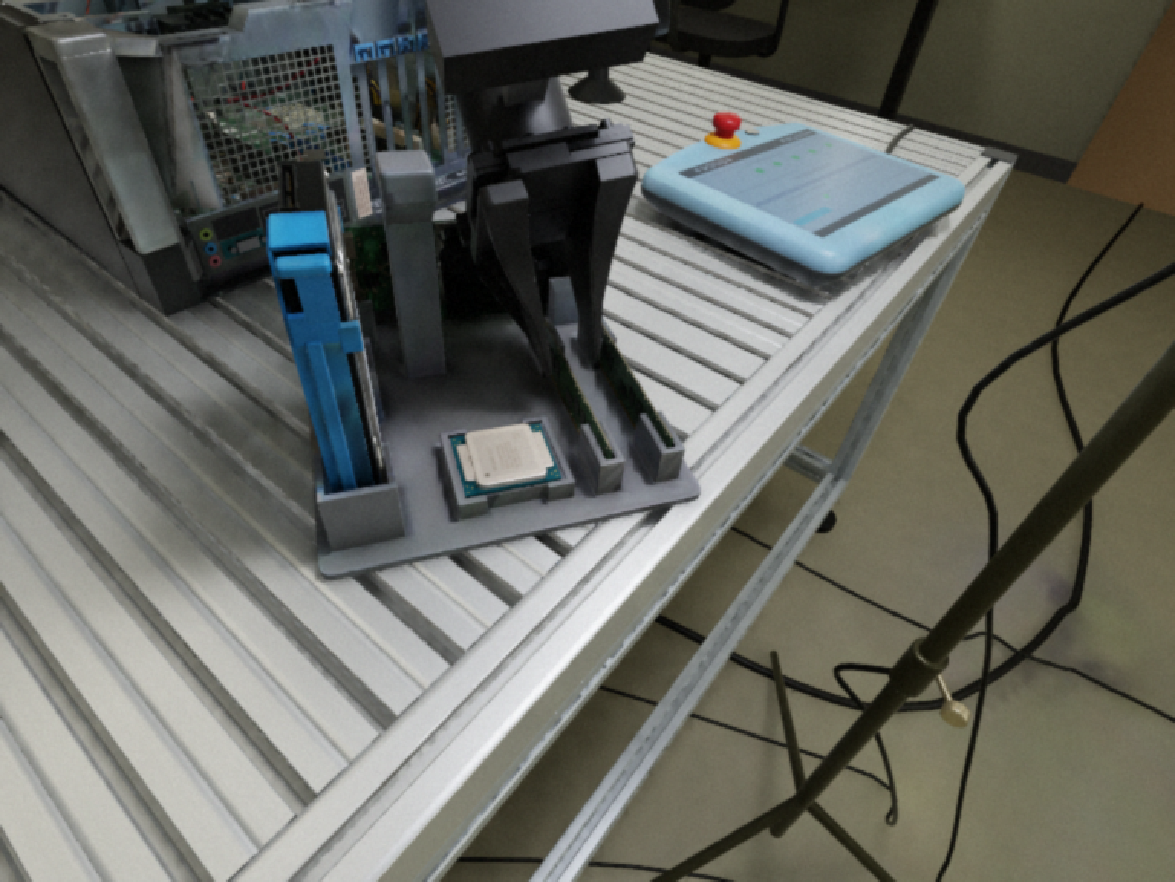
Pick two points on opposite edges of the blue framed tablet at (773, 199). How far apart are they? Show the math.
Real size ≈ 30.1 cm
Opposite edges: (641, 190), (952, 212)
Size in pixels = √((952 − 641)² + (212 − 190)²) = 312 px
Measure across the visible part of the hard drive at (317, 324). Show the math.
Real size ≈ 2.8 cm
Opposite edges: (286, 331), (357, 317)
Size in pixels = √((357 − 286)² + (331 − 317)²) = 72 px
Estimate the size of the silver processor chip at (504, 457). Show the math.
Real size ≈ 5.2 cm
Opposite edges: (457, 467), (550, 449)
Size in pixels = √((550 − 457)² + (467 − 449)²) = 95 px
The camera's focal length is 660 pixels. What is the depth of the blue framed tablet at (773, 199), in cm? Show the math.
Depth = focal length × real size ÷ size in pixels = 660 × 30.1 ÷ 312 = 63.7 cm
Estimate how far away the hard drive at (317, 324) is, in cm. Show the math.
Depth = focal length × real size ÷ size in pixels = 660 × 2.8 ÷ 72 = 25.7 cm
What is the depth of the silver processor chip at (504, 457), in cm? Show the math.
Depth = focal length × real size ÷ size in pixels = 660 × 5.2 ÷ 95 = 36.1 cm
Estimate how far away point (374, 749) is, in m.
0.267
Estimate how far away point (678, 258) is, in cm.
59.4
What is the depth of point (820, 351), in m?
0.500
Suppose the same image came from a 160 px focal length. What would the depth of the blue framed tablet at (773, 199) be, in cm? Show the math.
Depth = focal length × real size ÷ size in pixels = 160 × 30.1 ÷ 312 = 15.4 cm
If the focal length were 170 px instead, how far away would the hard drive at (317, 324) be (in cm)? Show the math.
Depth = focal length × real size ÷ size in pixels = 170 × 2.8 ÷ 72 = 6.6 cm
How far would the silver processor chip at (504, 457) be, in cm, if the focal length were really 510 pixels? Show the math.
Depth = focal length × real size ÷ size in pixels = 510 × 5.2 ÷ 95 = 27.9 cm
